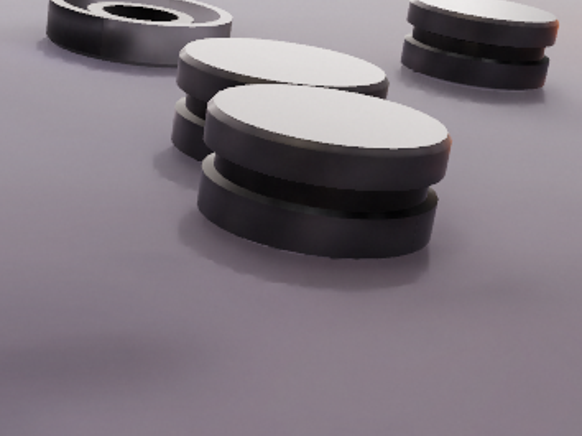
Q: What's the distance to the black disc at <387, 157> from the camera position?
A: Maybe 17.2 cm.
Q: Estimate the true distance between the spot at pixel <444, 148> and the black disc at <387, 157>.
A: Straight line: 1.2 cm.
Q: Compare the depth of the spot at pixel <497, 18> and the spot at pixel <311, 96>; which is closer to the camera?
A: The spot at pixel <311, 96> is nearer.
